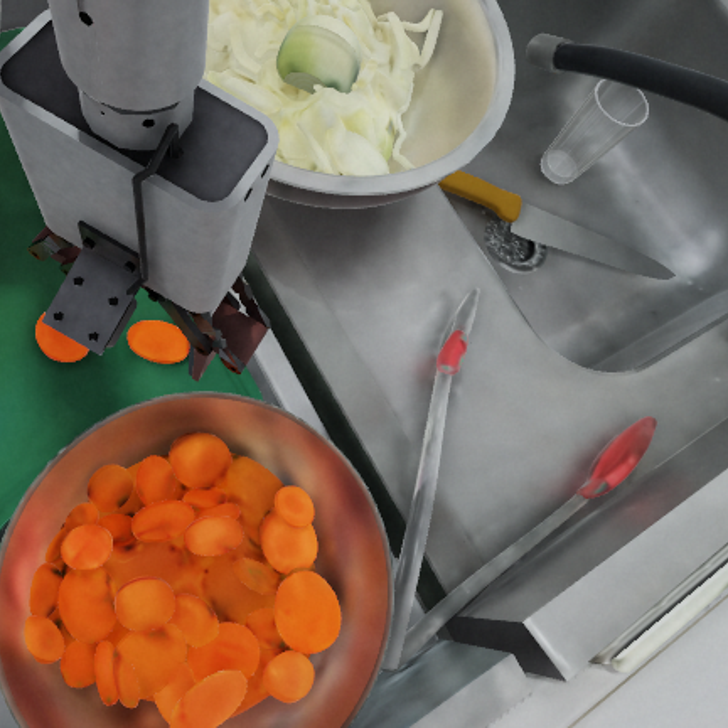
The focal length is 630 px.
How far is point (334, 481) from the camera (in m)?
0.416
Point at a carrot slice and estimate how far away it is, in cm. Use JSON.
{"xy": [228, 688], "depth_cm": 36.9}
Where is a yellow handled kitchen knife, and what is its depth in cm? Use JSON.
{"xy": [550, 231], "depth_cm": 87.2}
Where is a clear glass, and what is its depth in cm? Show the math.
Pixel: (619, 105)
Opposite edges: (574, 114), (610, 149)
Span in pixels = √((610 − 574)² + (149 − 114)²) = 50 px
True span ≈ 6.5 cm
Depth = focal length × true span / span in pixels = 630 × 6.5 / 50 = 81.9 cm
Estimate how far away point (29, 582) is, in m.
0.373
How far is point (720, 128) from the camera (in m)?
0.823
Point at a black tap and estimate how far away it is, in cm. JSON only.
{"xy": [701, 95], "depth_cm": 44.3}
